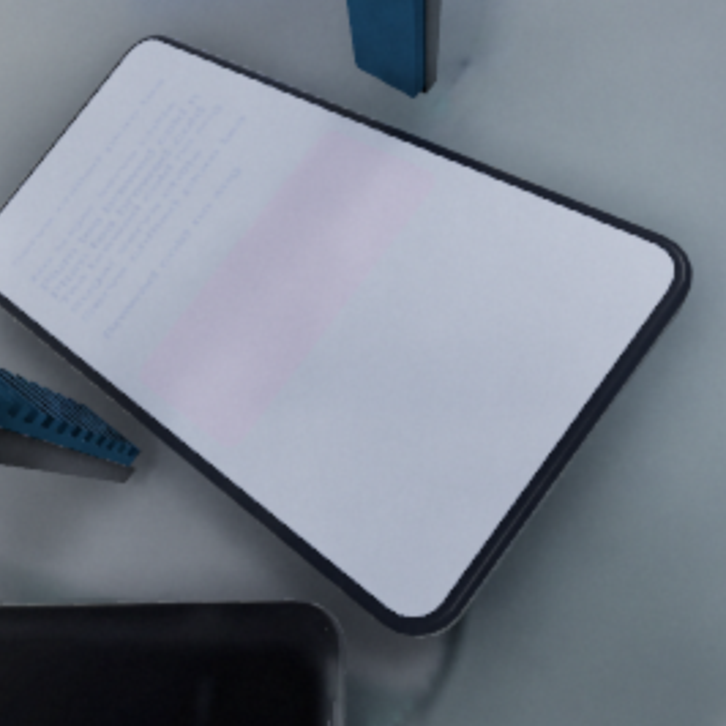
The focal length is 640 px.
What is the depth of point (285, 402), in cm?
12.2
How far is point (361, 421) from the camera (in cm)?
11.5
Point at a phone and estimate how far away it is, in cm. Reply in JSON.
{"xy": [184, 192], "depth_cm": 14.6}
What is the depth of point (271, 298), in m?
0.130
